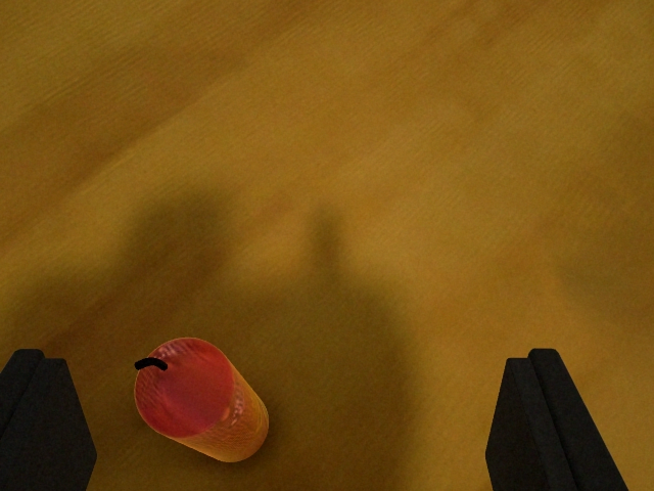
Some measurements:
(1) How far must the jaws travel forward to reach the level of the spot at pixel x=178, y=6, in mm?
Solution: 258 mm from the fingertips.
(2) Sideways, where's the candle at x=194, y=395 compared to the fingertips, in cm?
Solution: Estimate: 2.7 cm to the left.
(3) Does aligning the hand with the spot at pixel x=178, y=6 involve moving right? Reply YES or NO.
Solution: NO
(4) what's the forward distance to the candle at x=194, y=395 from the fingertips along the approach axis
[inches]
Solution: Roughly 1.7 in.
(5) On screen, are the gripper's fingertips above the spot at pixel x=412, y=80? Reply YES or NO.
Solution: NO.
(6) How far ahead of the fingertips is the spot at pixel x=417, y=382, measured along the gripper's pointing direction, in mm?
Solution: Around 97 mm forward.
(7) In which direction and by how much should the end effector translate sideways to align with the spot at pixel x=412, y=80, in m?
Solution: For the spot at pixel x=412, y=80: 0.044 m to the right.
